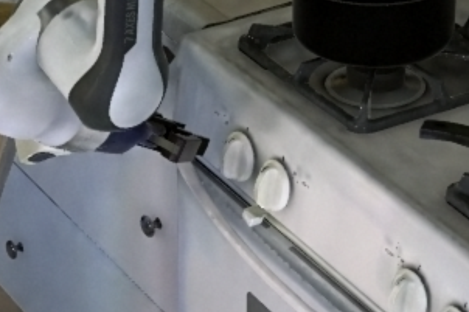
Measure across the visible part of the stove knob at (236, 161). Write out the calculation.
True span ≈ 5.6 cm
Opposite edges: (236, 131), (236, 180)
Apparent span = 180 - 131 = 49 px
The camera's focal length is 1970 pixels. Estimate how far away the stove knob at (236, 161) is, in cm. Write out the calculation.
Depth = focal length * true span / apparent span = 1970 * 5.6 / 49 = 225.1 cm
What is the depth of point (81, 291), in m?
2.996
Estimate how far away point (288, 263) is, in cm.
221.5
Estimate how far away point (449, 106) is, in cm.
217.4
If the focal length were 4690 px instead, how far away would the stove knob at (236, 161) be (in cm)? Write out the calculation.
Depth = focal length * true span / apparent span = 4690 * 5.6 / 49 = 536.0 cm
